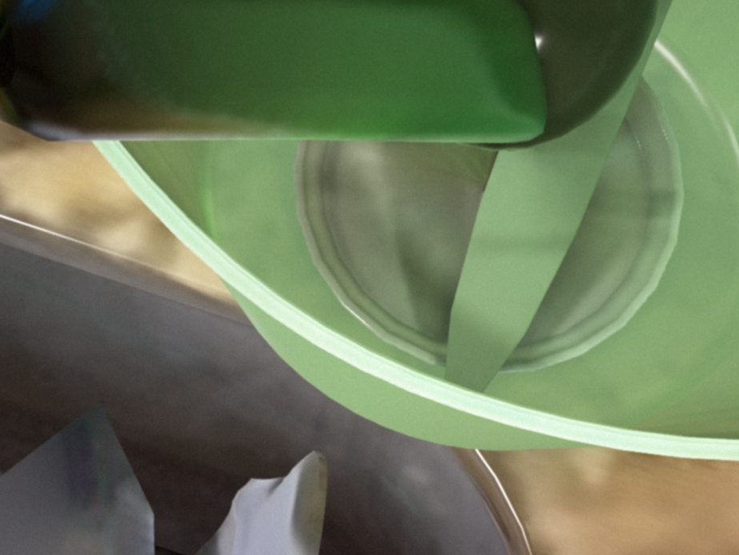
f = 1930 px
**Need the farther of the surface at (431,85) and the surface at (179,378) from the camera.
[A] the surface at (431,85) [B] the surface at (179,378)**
B

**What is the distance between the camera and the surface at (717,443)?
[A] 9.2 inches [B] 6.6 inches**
A

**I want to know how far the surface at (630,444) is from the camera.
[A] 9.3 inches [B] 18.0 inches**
A

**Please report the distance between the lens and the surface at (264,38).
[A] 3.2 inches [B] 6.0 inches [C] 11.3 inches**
B

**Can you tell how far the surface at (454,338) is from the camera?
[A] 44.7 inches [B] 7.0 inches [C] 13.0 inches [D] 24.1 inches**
C

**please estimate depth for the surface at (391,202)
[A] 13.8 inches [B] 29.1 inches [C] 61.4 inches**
A

